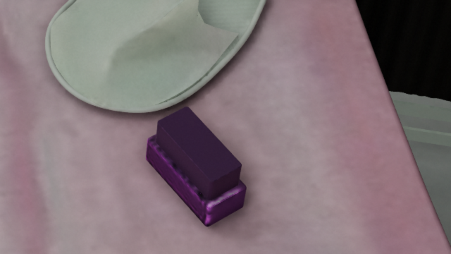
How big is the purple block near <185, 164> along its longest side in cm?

7.3cm

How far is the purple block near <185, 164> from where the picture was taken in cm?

93.7cm

